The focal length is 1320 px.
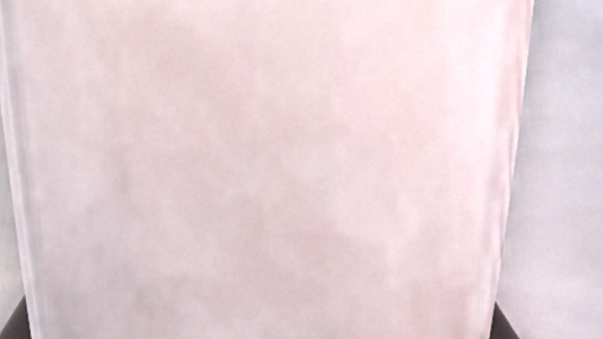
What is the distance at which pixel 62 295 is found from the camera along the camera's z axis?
81 millimetres

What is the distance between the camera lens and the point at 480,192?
78 mm

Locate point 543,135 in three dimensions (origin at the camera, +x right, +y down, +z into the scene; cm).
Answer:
(2.0, -0.3, 11.0)

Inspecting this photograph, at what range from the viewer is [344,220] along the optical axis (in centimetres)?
7.7

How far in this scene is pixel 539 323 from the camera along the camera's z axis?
12.6 centimetres

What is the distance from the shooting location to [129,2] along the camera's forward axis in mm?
69

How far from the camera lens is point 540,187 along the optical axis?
115 millimetres

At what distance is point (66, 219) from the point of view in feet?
0.255

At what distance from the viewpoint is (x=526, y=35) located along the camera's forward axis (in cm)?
7.4

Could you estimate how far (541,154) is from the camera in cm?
11.2

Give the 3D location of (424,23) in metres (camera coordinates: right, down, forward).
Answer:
(0.007, -0.008, 0.071)

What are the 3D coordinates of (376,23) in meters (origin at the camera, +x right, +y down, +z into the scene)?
(0.004, -0.008, 0.070)
